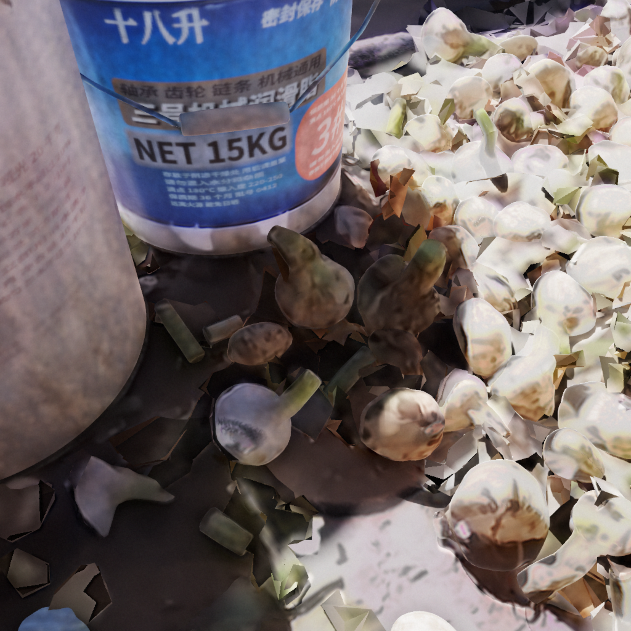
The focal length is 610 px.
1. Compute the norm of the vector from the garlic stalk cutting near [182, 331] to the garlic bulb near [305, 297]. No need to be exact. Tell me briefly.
Close to 10 cm.
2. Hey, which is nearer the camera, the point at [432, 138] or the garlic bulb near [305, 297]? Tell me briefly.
Looks like the garlic bulb near [305, 297].
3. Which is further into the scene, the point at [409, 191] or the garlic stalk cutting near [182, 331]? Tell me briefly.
The farther one is the point at [409, 191].
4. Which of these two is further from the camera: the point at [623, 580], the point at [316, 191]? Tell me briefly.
It's the point at [316, 191].
